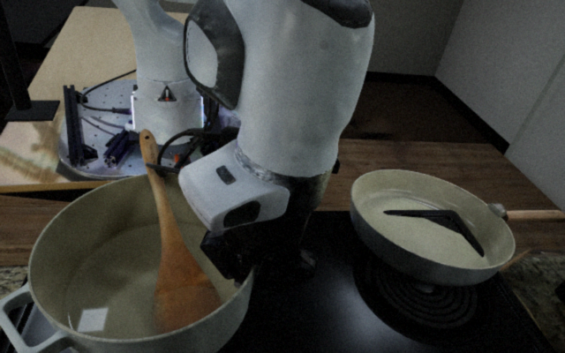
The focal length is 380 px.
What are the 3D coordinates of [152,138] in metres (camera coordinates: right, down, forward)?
(-0.183, -0.053, 0.534)

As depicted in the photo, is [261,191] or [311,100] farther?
[261,191]

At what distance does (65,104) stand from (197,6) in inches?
29.14

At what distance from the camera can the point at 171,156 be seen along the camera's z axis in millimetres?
837

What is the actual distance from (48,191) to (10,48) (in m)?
0.34

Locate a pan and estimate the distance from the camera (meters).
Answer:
(377, 191), 0.795 meters

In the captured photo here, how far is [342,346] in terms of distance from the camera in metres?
0.52

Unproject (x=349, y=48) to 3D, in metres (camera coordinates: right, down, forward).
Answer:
(0.043, -0.082, 0.243)

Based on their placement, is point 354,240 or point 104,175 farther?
point 104,175

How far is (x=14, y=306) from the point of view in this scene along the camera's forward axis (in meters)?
0.38

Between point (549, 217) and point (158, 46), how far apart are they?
805mm

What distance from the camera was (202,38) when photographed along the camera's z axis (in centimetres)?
30.0

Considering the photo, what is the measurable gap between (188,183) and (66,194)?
61.3cm

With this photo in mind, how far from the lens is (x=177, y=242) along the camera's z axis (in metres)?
0.49

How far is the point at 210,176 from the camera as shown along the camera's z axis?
1.013 feet

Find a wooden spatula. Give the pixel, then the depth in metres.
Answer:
[180, 265], 0.488 metres

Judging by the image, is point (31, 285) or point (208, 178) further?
point (31, 285)

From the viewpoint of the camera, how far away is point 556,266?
78.9cm

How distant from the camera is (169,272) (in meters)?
0.48
